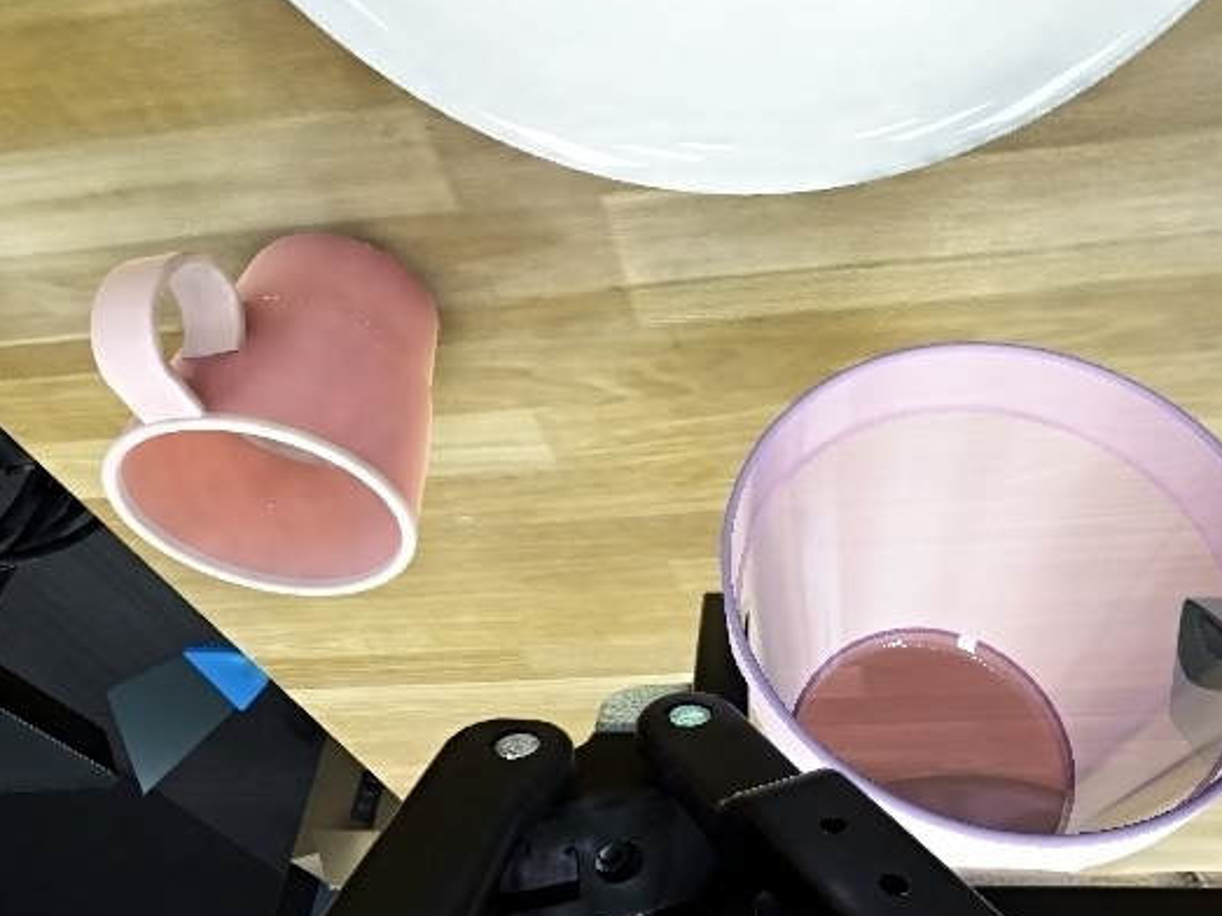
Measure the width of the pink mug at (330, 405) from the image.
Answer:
Approximately 6.0 centimeters
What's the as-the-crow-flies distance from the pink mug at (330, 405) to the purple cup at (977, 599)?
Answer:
Approximately 13.4 centimeters
